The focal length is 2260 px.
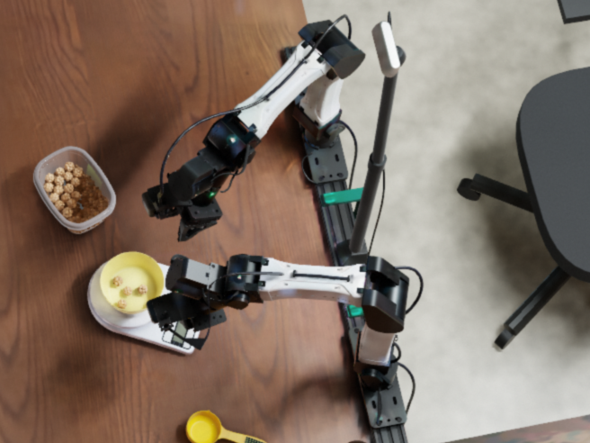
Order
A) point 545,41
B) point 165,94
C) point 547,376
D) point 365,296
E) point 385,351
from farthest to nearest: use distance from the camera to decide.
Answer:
1. point 545,41
2. point 547,376
3. point 165,94
4. point 385,351
5. point 365,296

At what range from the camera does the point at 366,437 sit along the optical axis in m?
4.188

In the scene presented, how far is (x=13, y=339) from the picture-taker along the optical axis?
420.9 cm

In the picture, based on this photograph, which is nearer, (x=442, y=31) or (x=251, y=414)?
(x=251, y=414)

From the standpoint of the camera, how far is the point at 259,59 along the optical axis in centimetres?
447.5

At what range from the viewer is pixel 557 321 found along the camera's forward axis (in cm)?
510.6

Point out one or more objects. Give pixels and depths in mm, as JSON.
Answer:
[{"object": "yellow measuring scoop", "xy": [204, 430], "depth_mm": 4164}]

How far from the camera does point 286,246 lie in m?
4.325

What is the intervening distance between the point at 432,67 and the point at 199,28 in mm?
986

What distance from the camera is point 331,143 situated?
4367 mm

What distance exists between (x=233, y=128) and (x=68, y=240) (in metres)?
0.504

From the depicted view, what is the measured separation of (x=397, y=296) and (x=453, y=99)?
1.535 meters

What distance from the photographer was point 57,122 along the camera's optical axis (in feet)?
14.400

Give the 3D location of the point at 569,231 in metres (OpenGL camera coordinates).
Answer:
(0.568, -0.021, -4.668)

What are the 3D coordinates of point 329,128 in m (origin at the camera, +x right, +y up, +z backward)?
(0.065, 0.176, -4.258)

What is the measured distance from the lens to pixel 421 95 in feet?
17.392

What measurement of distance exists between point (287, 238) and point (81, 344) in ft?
1.468

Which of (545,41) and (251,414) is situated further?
(545,41)
